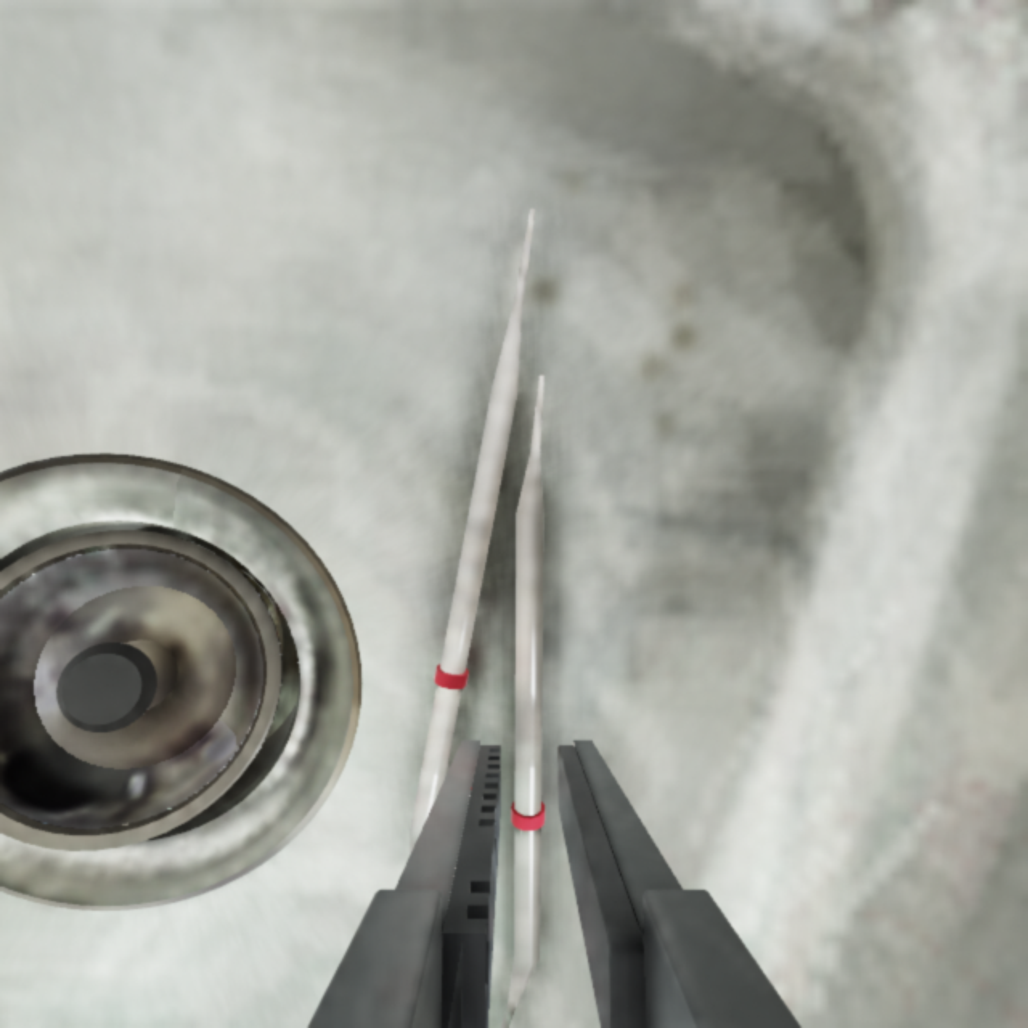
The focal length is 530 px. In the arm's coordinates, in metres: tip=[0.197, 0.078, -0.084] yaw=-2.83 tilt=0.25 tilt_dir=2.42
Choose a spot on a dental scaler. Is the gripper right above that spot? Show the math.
Dental scaler: pixel (529, 917)
Spot straight below the gripper: (519, 747)
Gap right in the picture ≈ 0.002 m
Gap up in the picture ≈ -0.036 m
Picture right, in the arm's axes = (cos(yaw), sin(yaw)) = (cos(-2.83), sin(-2.83)) = (-0.952, -0.307)
Picture up, in the arm's axes = (-sin(yaw), cos(yaw)) = (0.307, -0.952)
Move = gap right × picture right + gap up × picture up = 0.002 × (-0.952, -0.307) + (-0.036) × (0.307, -0.952) = (-0.013, 0.034) m
Target = tip + move = (0.197, 0.078) + (-0.013, 0.034) = (0.184, 0.112) m
Length of the move = √((-0.013)² + 0.034²) = 0.036 m
Lined up (within 0.02 m)? 0.036 ≥ 0.02, so no
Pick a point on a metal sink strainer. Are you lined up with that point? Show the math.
Metal sink strainer: pixel (155, 741)
Spot straight below the gripper: (519, 747)
Gap right in the picture ≈ -0.081 m
Gap up in the picture ≈ -0.003 m
Picture right, in the arm's axes = (cos(yaw), sin(yaw)) = (cos(-2.83), sin(-2.83)) = (-0.952, -0.307)
Picture up, in the arm's axes = (-sin(yaw), cos(yaw)) = (0.307, -0.952)
Move = gap right × picture right + gap up × picture up = -0.081 × (-0.952, -0.307) + (-0.003) × (0.307, -0.952) = (0.076, 0.028) m
Target = tip + move = (0.197, 0.078) + (0.076, 0.028) = (0.273, 0.106) m
Length of the move = √(0.076² + 0.028²) = 0.081 m
Lined up (within 0.02 m)? 0.081 ≥ 0.02, so no
